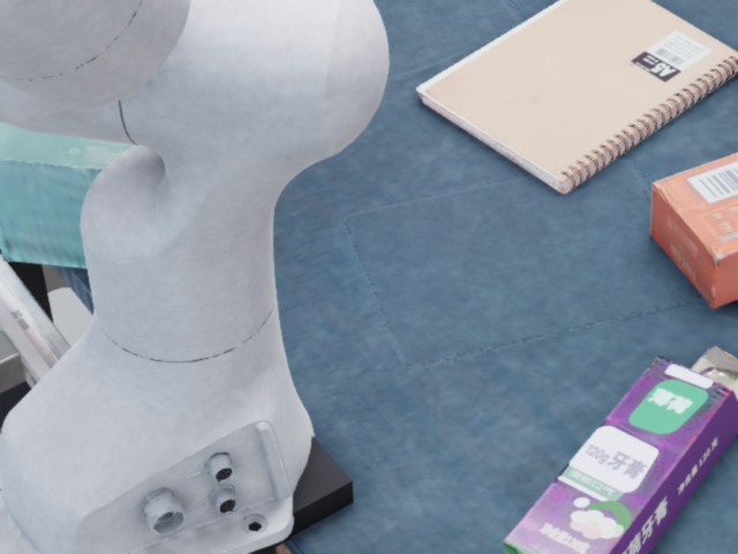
depth check: the notebook seen at (575, 109) vs point (81, 350), which is farther -> notebook seen at (575, 109)
Say the depth of point (110, 13). [feet] -> 2.9
Estimate the distance between the camera and point (187, 389). [feet] -> 4.0
does point (141, 352) sit closer to the lens than point (618, 82) does
(Y/N) -> Y
Tell me how far into the scene point (223, 476) sits, measured from the camera. [feet] -> 4.0
Checking: how far is point (618, 82) from point (141, 352), in feet? -> 1.8
